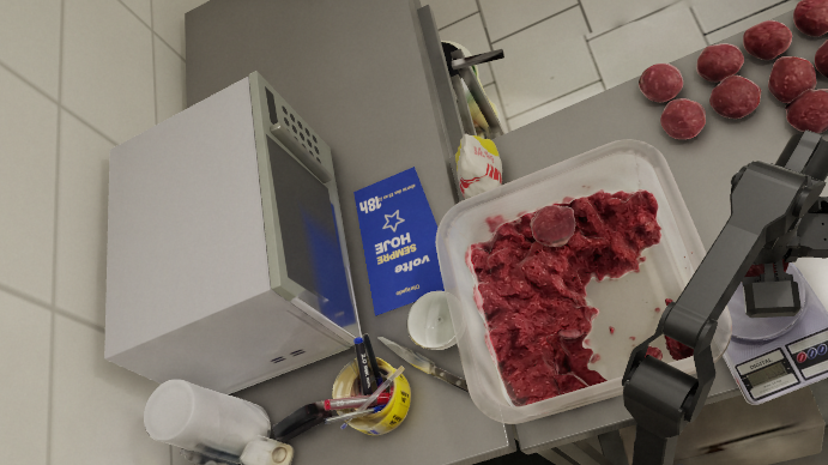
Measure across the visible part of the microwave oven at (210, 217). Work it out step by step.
Real size ~ 53.4 cm
Endpoints: (192, 105), (240, 389)
Apparent size = sqrt((240 - 192)**2 + (389 - 105)**2) = 288 px
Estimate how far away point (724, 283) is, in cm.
84.4
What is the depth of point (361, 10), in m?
1.814
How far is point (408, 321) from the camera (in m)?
1.349
